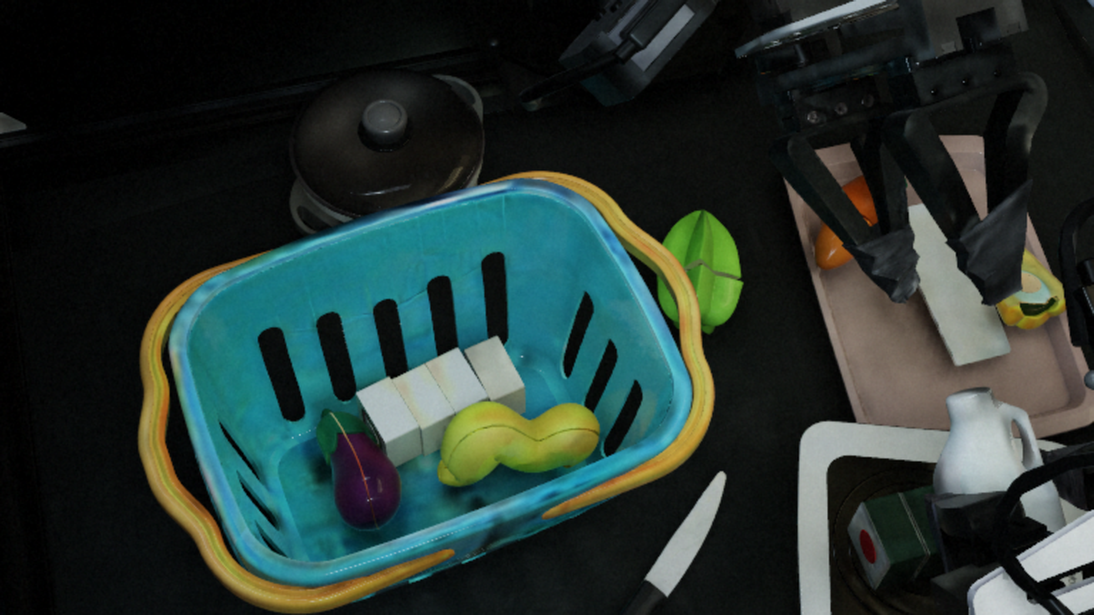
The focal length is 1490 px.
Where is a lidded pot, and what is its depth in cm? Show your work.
Position in the image: (362, 120)
Opposite edges: (290, 163), (475, 112)
Span in the image = √((475 − 290)² + (163 − 112)²) = 192 px
Physical span ≈ 11.7 cm
Depth = focal length × physical span ÷ span in the image = 1490 × 11.7 ÷ 192 = 90.8 cm
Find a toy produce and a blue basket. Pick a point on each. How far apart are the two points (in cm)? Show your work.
Toy produce: at (542, 447), depth ≈ 82.8 cm
Blue basket: at (208, 353), depth ≈ 77.0 cm
Gap across the image ≈ 18.1 cm
Depth gap = 82.8 − 77.0 = 5.8 cm
Total distance = √(gap across the image² + depth gap²) = √(18.1² + 5.8²) = 19.0 cm
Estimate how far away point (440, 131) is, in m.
0.894
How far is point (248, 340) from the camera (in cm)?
79.4
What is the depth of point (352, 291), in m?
0.806
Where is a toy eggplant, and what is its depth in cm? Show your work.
Position in the image: (369, 480)
Opposite edges: (331, 474), (389, 458)
Span in the image = √((389 − 331)² + (474 − 458)²) = 60 px
Physical span ≈ 3.3 cm
Depth = focal length × physical span ÷ span in the image = 1490 × 3.3 ÷ 60 = 82.0 cm
